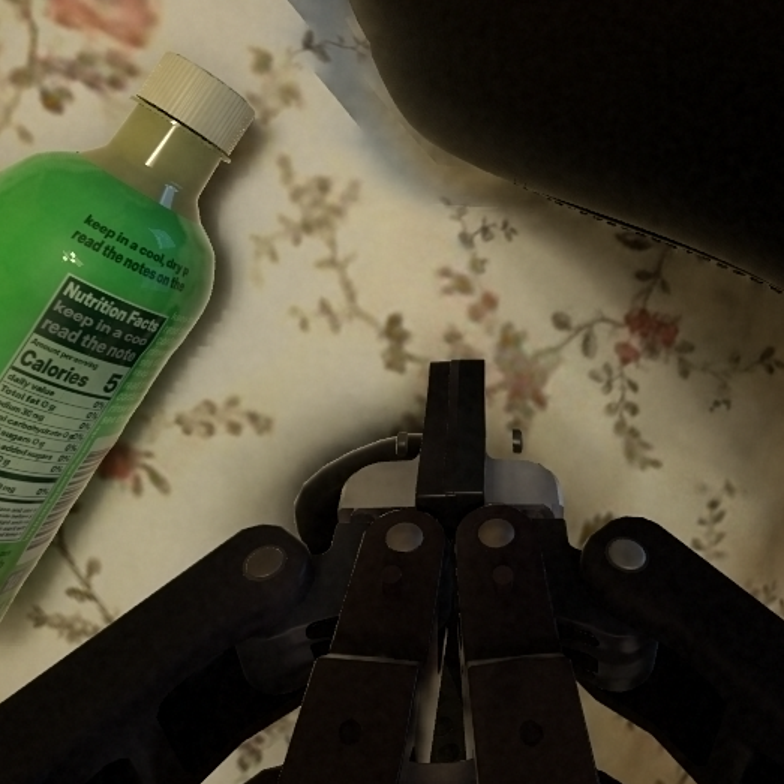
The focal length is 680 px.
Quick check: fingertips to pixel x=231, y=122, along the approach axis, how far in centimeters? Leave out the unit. 8.8
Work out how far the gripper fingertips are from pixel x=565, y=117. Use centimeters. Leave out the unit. 5.9
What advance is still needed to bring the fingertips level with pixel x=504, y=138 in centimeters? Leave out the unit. 3.7
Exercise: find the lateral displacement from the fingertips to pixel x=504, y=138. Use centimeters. right by 1.0
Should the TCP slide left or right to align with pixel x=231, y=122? left
